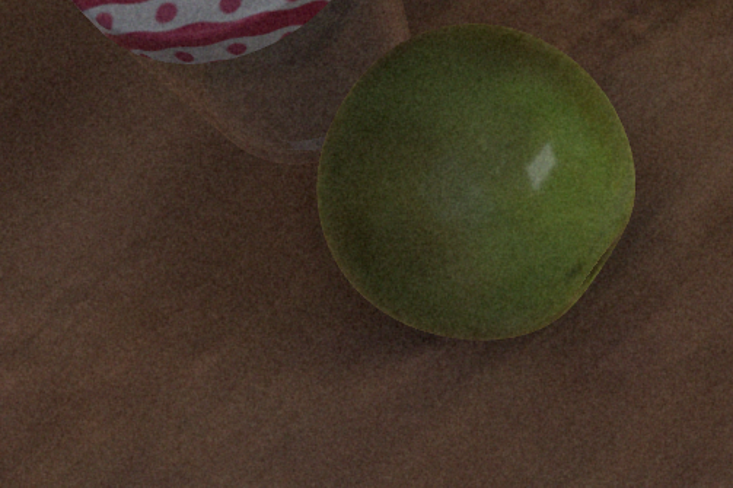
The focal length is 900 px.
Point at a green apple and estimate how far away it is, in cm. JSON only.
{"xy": [469, 118], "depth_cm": 20.0}
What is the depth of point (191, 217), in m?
0.298
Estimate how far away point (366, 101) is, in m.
0.217
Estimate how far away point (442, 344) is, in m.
0.265
